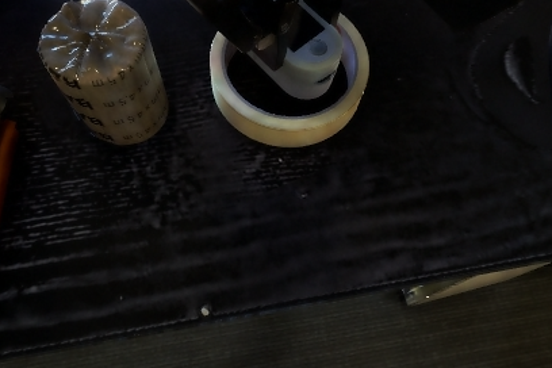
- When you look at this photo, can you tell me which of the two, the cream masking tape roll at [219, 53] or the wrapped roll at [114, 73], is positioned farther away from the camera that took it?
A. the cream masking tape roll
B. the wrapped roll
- A.
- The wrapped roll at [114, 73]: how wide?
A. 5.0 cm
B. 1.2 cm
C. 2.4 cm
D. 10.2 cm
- A.
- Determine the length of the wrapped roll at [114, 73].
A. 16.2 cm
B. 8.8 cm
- B.
